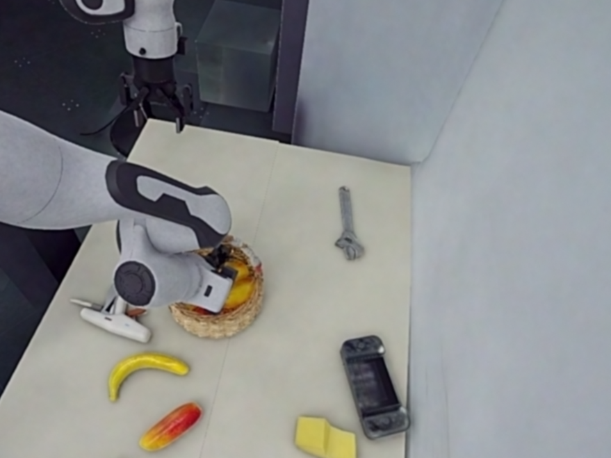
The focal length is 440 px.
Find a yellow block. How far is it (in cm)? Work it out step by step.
Position in the image: (319, 437)
Edge pixels: (296, 427), (355, 451)
Span in the image = sqrt((355 - 296)^2 + (451 - 427)^2) = 64 px
Physical span: about 12.0 cm
Distance from the camera = focal length * physical span / span in the image = 440 * 12.0 / 64 = 82.5 cm
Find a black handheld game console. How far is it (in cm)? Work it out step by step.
Position in the image: (371, 405)
Edge pixels: (359, 337), (390, 437)
Span in the image = sqrt((390 - 359)^2 + (437 - 337)^2) = 105 px
Physical span: about 20.6 cm
Distance from the camera = focal length * physical span / span in the image = 440 * 20.6 / 105 = 86.3 cm
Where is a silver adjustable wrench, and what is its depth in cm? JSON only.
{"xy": [350, 244], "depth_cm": 113.5}
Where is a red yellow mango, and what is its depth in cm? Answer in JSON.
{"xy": [162, 438], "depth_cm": 80.3}
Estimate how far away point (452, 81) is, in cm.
101.2
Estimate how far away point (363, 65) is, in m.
1.097
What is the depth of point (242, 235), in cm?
112.6
